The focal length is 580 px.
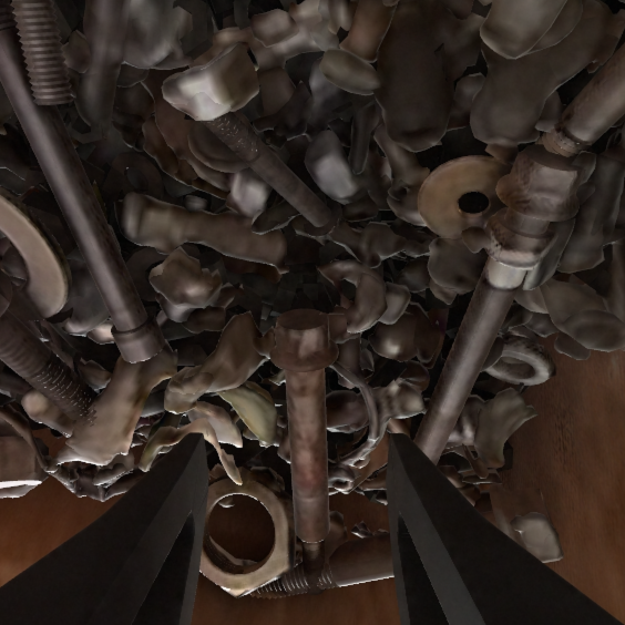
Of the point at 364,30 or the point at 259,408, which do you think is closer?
the point at 364,30

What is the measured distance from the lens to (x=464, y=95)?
0.117 meters

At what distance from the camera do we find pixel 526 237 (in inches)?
4.66

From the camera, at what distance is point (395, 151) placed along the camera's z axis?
0.435ft

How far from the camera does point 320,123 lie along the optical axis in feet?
0.475

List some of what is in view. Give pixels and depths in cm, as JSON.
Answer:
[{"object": "rusty flanged bolt", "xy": [309, 333], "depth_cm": 13.7}, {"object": "long dark bolt", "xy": [135, 339], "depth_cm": 14.1}]

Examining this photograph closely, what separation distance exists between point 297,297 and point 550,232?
2.99 inches

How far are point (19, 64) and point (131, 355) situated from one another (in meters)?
0.069

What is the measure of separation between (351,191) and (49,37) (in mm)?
74

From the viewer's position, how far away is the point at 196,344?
16.0cm

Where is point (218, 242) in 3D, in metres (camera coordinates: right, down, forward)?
(-0.024, -0.018, 0.149)

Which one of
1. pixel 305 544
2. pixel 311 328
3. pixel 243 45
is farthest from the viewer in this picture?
pixel 305 544

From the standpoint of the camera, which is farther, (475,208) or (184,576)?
(475,208)

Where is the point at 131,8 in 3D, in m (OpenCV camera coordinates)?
(-0.041, -0.068, 0.126)

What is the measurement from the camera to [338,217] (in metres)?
0.150

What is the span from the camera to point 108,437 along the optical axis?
0.158 metres

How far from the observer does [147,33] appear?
5.03 inches

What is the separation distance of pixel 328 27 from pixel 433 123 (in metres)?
0.032
